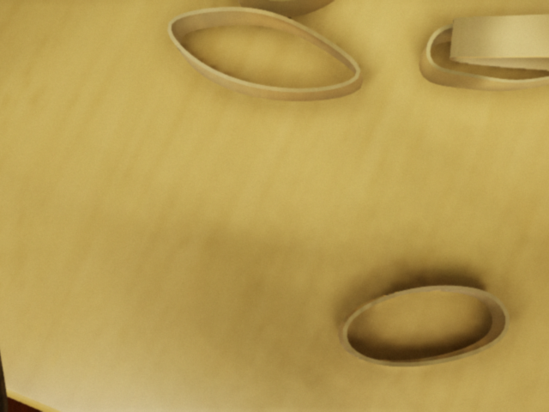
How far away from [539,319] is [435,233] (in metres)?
0.043

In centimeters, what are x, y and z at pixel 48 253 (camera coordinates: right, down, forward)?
(-7.5, 1.6, 24.2)

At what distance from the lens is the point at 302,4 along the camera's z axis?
24.8 cm

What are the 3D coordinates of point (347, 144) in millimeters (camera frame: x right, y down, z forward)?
(25, -21, 250)

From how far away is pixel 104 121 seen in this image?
24.9cm

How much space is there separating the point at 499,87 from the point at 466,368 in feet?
0.308

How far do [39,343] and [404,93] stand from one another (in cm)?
14.8

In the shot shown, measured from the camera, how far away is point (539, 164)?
0.251 metres

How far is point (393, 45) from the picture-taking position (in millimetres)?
256

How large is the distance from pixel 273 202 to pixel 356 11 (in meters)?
0.074

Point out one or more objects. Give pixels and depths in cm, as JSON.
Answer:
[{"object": "brown ring", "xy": [503, 324], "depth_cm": 23.1}, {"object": "rubber band", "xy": [441, 73], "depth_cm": 24.3}]

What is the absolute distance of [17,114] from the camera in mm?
249

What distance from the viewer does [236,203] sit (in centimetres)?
24.6

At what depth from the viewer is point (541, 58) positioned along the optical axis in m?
0.241

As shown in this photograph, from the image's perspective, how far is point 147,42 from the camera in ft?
0.833
